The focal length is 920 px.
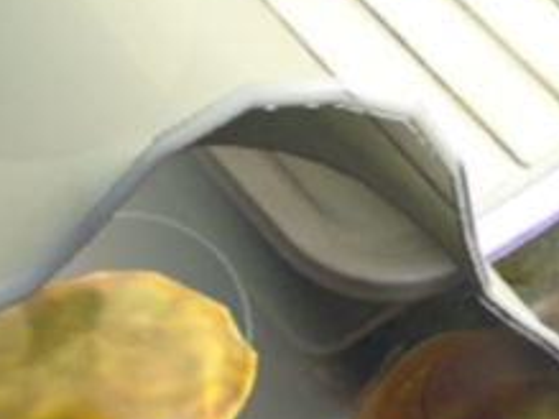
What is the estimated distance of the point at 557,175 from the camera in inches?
12.80

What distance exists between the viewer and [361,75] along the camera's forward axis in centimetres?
34.2

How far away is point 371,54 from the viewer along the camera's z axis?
13.64 inches

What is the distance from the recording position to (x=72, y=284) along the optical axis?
0.622 ft

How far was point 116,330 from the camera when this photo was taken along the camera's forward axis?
17.1 centimetres

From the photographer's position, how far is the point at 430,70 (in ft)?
1.14

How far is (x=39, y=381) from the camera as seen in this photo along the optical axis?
161 mm

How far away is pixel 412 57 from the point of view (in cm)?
35.1

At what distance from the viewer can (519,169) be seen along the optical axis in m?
0.33

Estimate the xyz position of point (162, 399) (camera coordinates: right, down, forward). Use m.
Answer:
(-0.021, 0.034, 0.160)
